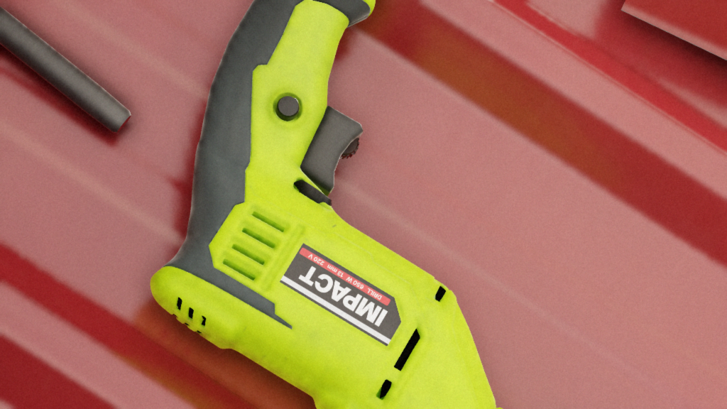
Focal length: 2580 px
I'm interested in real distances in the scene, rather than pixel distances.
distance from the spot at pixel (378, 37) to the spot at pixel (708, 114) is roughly 0.2 m
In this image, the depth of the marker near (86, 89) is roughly 1.3 m.
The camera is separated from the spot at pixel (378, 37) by 1.3 m.
